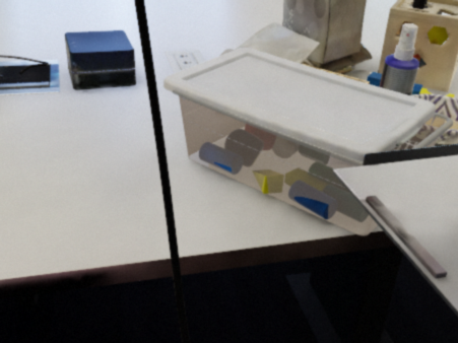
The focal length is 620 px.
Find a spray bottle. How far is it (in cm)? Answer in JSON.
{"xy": [395, 63], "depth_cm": 92.9}
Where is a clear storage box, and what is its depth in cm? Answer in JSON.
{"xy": [258, 148], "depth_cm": 82.0}
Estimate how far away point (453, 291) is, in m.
0.472
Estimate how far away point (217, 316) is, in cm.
171.3
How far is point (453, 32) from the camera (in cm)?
114.5
